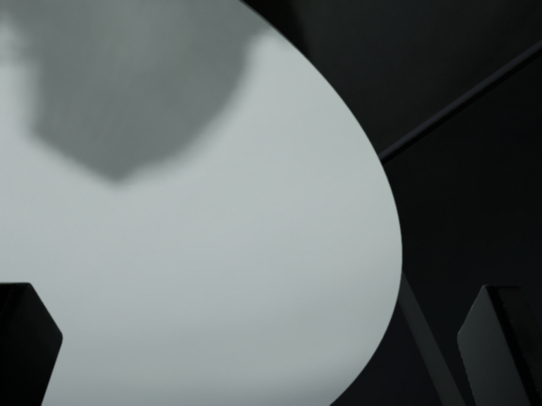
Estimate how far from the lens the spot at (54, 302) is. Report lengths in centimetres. 49.3 centimetres
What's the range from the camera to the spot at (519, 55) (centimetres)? 154.1 centimetres
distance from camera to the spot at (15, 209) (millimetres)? 413 millimetres
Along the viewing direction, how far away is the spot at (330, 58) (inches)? 57.1 inches
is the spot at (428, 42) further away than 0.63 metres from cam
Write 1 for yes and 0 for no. 1
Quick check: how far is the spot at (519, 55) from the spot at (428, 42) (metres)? 0.324 metres
